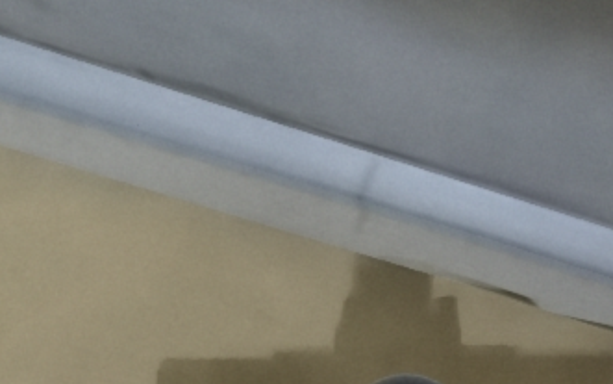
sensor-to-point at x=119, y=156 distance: 0.234 meters.
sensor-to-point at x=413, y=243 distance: 0.217 meters.
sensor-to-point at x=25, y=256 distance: 0.270 meters.
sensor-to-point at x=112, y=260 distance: 0.267 meters.
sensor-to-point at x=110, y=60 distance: 0.198 meters.
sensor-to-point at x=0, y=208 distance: 0.275 meters.
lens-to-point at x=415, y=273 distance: 0.257 meters.
